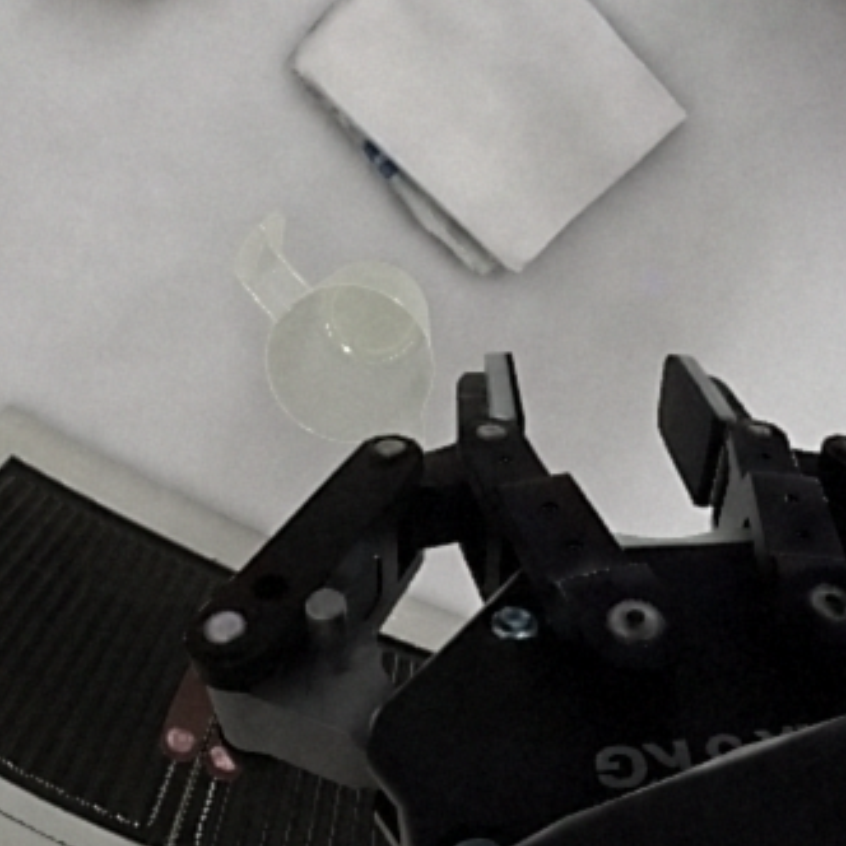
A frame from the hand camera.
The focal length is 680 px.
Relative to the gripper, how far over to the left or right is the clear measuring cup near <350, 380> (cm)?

Roughly 9.0 cm left.

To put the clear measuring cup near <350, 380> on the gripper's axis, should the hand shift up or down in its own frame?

You'd move down.

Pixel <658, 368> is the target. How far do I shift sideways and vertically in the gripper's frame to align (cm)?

Move 9.5 cm right and 9.1 cm down.

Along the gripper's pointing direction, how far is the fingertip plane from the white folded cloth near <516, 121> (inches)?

It's 8.1 in.

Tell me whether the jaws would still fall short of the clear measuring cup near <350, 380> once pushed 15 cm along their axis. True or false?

true

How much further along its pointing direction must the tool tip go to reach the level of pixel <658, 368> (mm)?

Estimated 217 mm.

